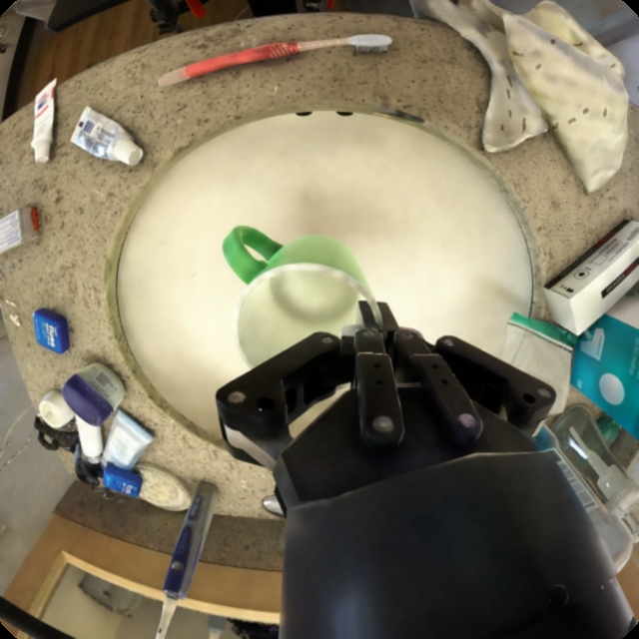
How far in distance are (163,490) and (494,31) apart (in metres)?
0.620

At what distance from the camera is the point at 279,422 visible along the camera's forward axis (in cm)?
8.6

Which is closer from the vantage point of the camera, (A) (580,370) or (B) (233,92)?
(B) (233,92)

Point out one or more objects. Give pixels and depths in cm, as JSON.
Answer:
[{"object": "clear pump bottle", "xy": [592, 446], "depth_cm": 22.4}, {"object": "small white box", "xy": [580, 310], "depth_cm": 19.5}, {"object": "toiletry bottle", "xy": [87, 384], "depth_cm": 22.6}, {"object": "toothbrush", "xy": [195, 71], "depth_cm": 16.7}, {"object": "crumpled patterned cloth", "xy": [573, 89], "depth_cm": 12.5}]

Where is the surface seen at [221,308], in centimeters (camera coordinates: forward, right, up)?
(37.1, -12.5, 1.5)

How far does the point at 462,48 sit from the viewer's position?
0.533ft

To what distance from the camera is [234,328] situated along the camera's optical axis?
14.8 cm

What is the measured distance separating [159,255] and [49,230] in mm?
133

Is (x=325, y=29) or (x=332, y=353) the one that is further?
(x=325, y=29)

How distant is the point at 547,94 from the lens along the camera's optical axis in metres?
0.146

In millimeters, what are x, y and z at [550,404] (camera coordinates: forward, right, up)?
(86, 86, -32)

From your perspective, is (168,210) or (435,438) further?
(168,210)

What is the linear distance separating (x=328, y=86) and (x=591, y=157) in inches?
9.31

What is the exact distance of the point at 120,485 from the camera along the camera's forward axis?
0.283 m

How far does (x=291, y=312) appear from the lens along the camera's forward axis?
229mm

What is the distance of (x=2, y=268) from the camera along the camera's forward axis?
0.227 metres

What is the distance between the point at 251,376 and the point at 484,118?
255 mm

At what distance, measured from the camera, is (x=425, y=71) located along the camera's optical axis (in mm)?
174
